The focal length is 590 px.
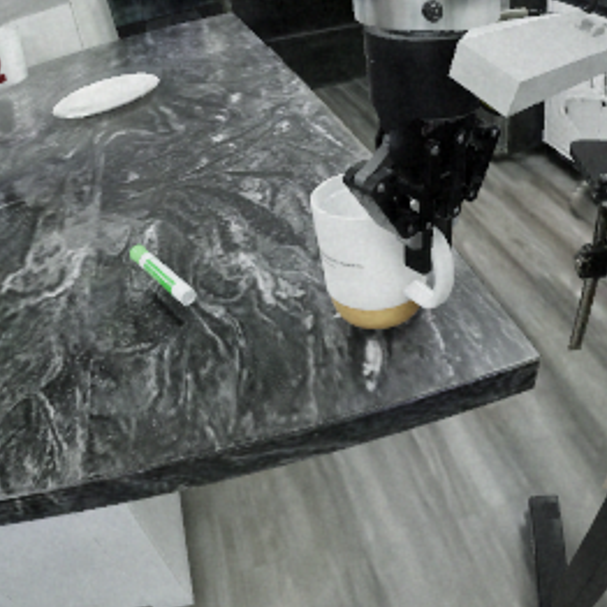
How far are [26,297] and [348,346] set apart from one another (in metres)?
0.37

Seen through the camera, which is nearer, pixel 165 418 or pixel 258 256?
pixel 165 418

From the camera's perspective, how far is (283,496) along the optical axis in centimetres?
147.5

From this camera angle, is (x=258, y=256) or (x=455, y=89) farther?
(x=258, y=256)

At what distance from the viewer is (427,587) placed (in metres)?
1.23

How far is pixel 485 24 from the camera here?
0.942 ft

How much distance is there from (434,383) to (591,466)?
1.24 metres

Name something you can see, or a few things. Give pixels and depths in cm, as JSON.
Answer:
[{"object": "white plate", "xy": [79, 107], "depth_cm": 112.2}]

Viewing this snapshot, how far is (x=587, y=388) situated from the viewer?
1.61 m

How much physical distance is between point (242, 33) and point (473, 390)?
50.36 inches

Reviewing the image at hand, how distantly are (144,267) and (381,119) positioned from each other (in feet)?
1.12

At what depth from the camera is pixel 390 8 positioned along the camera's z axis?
11.19 inches

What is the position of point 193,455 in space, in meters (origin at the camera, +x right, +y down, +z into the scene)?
(-0.081, 0.113, 0.418)

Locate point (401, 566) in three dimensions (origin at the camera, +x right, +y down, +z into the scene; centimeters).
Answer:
(24.1, 62.1, 128.3)

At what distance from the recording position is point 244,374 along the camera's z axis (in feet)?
1.57

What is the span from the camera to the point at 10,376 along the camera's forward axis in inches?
19.91

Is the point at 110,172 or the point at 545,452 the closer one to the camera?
the point at 110,172

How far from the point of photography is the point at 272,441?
42.6cm
